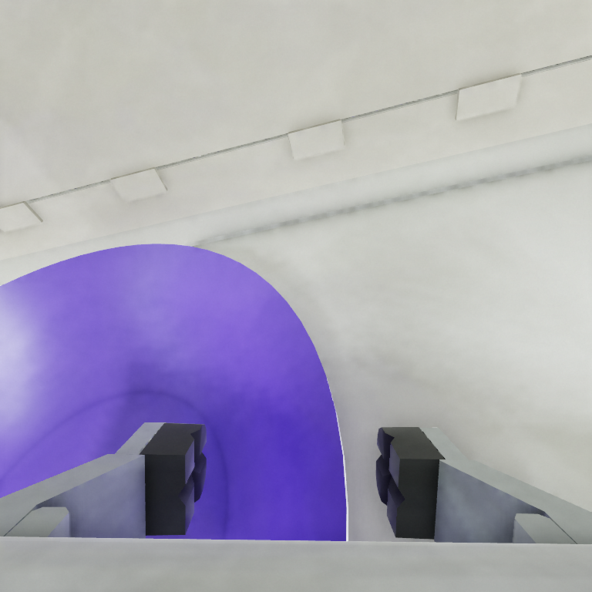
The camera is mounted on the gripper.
Input: How deep is the point at (x=581, y=458) relative to the fingertips, in the gripper's pointing direction (cm)?
Output: 1.5 cm
Input: What's the gripper-frame vertical offset between the gripper's line and the point at (x=581, y=458) (cm)?
Output: down: 1.2 cm
Input: Please tell me how far I should go up or down in the gripper frame to center on the point at (x=171, y=6).
A) down: 16.0 cm B) up: 16.0 cm
Output: B) up: 16.0 cm
Input: does the gripper need to shift right to line up with the point at (x=171, y=6)
A) Yes B) No
Output: B) No
Input: How far is the point at (x=171, y=6) beyond where the jaws currently end, along the gripper axis?
A) 12.2 cm B) 20.8 cm C) 7.2 cm
Output: C) 7.2 cm
Input: I want to know the distance between the gripper fingertips and the point at (x=63, y=427).
A) 12.6 cm B) 2.3 cm C) 4.1 cm D) 7.1 cm
Output: A) 12.6 cm
Input: Give me the side offset to the point at (x=581, y=458), measured from the fingertips.
A) left: 9.1 cm B) right: 9.1 cm
Output: B) right: 9.1 cm
